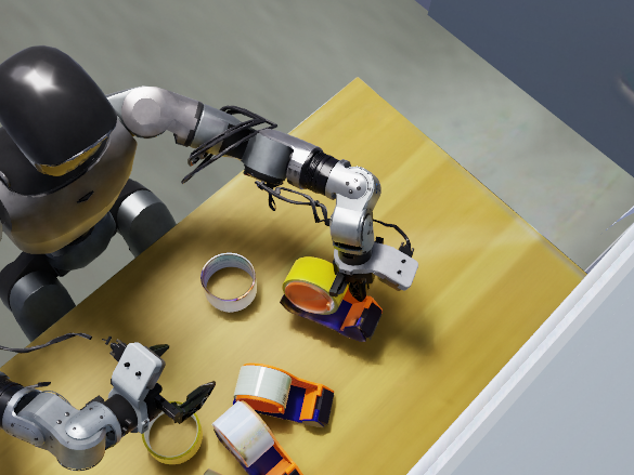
the white roll near (x=242, y=300) z-depth (millimetres) = 1290
nearest pick (the surface at (x=125, y=132), the surface at (x=57, y=126)) = surface at (x=57, y=126)
larger camera distance the surface at (x=94, y=449) or the surface at (x=181, y=124) = surface at (x=181, y=124)
camera range to the surface at (x=308, y=148) (millimetres) = 1140
3D distance between the surface at (x=308, y=148) and the white roll near (x=242, y=300) (millimetres) = 289
camera depth of the surface at (x=190, y=133) (millimetres) = 1127
est. distance the surface at (x=94, y=449) to the surface at (x=181, y=124) (millimetres) = 442
